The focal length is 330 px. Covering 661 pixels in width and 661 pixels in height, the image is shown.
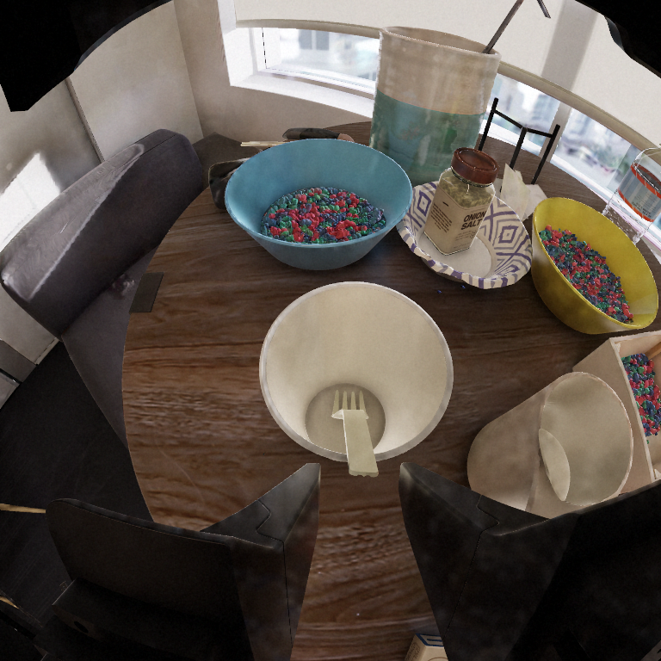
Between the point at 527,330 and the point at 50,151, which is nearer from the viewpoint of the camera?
the point at 527,330

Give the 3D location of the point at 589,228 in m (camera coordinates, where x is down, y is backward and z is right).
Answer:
(-0.124, -0.306, 0.315)

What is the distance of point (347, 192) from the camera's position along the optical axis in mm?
358

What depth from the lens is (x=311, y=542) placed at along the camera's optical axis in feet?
0.24

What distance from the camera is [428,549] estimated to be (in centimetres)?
6.8

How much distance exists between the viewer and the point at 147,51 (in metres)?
0.94

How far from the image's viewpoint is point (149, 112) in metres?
1.17

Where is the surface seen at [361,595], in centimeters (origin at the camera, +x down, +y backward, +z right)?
(18.5, -18.0, 2.2)

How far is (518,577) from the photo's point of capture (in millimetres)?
35

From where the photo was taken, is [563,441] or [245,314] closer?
[563,441]

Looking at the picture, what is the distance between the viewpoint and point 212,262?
0.32 metres

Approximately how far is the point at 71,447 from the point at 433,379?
168.1 cm

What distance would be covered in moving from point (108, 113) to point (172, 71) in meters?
0.37

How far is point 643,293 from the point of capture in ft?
0.83

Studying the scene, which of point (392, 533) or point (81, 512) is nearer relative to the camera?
point (81, 512)

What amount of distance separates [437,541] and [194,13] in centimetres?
170.0

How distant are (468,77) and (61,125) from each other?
1.52 meters
